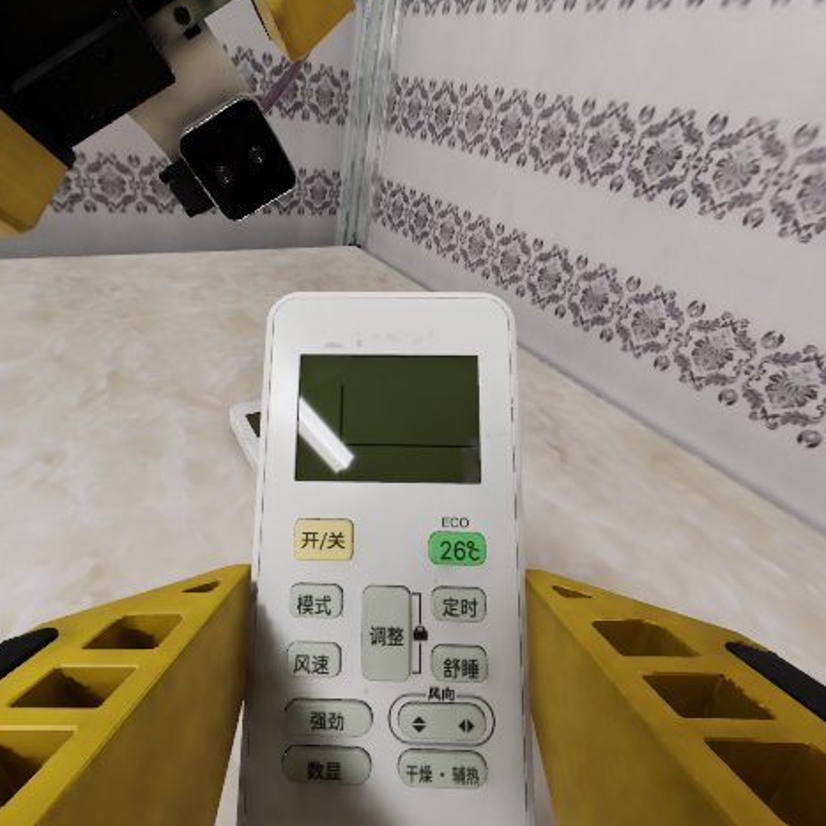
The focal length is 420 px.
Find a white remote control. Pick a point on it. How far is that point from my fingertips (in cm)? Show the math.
Where the fingertips would meet: pixel (386, 591), depth: about 9.1 cm
White remote control: pixel (397, 506), depth: about 8.4 cm
Ahead = object depth - fingertip depth = 8.4 - 9.1 = -0.7 cm
Right of the fingertips: about 0.2 cm
Down from the fingertips: about -1.9 cm
Total distance = sqrt(ahead^2 + right^2 + down^2) = sqrt((-0.7)^2 + 0.2^2 + (-1.9)^2) = 2.0 cm
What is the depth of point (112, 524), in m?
0.231
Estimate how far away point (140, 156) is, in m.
0.549
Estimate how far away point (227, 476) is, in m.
0.269
